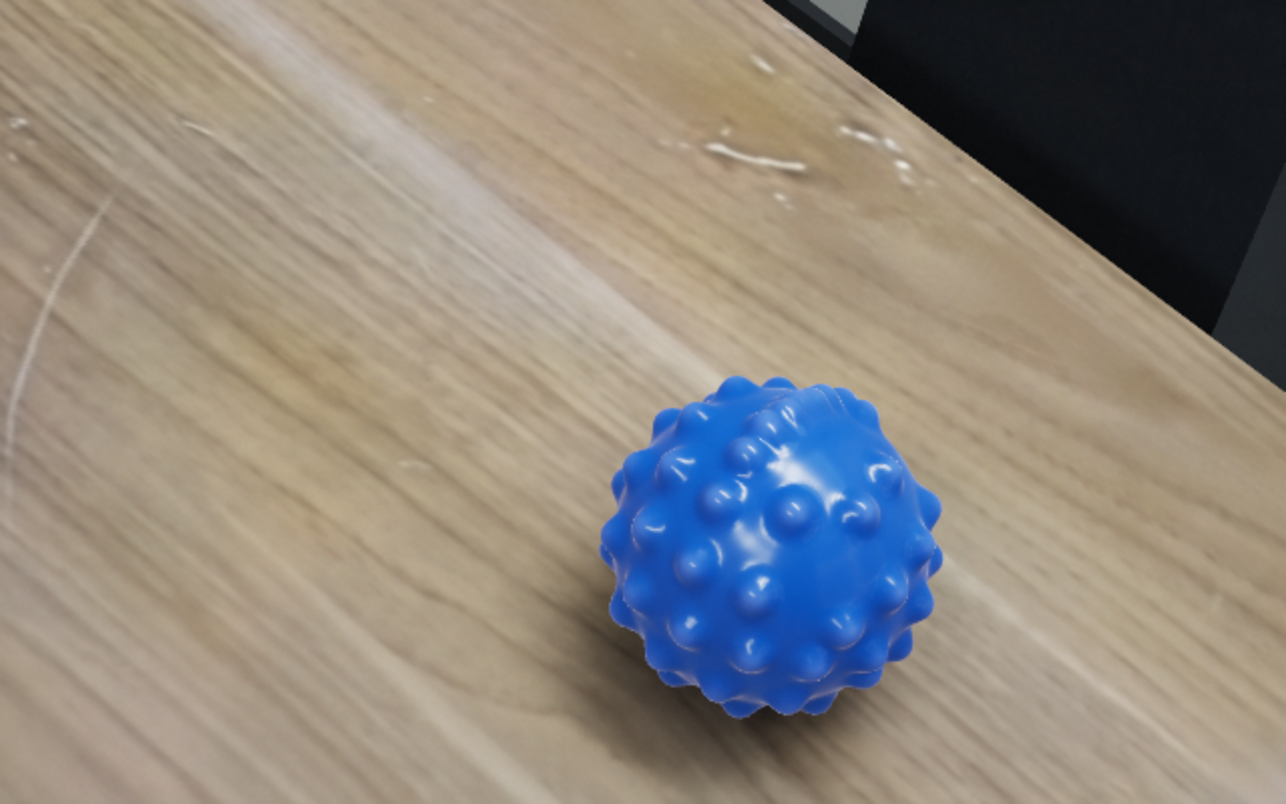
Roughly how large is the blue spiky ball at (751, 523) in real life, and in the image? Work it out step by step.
Physical size ≈ 6.1 cm
Edges: (671, 408), (866, 689)
Size in pixels = √((866 - 671)² + (689 - 408)²) = 342 px
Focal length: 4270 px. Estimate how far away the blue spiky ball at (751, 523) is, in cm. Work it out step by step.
Distance = focal length × physical size / size in pixels = 4270 × 6.1 / 342 = 76.2 cm
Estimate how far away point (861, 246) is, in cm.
88.4
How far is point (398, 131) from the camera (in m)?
0.878
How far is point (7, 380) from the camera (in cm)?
80.4
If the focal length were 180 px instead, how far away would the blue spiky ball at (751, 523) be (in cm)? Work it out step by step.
Distance = focal length × physical size / size in pixels = 180 × 6.1 / 342 = 3.2 cm
